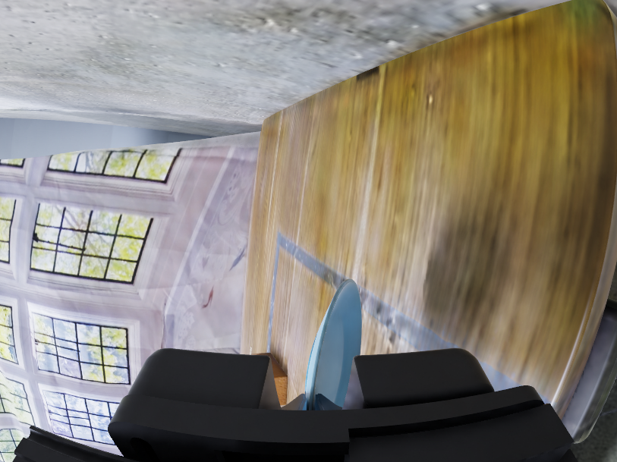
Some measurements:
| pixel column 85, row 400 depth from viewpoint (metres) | 0.716 |
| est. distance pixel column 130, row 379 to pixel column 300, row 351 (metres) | 0.584 |
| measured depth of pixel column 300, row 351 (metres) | 0.450 |
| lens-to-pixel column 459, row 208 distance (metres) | 0.202 |
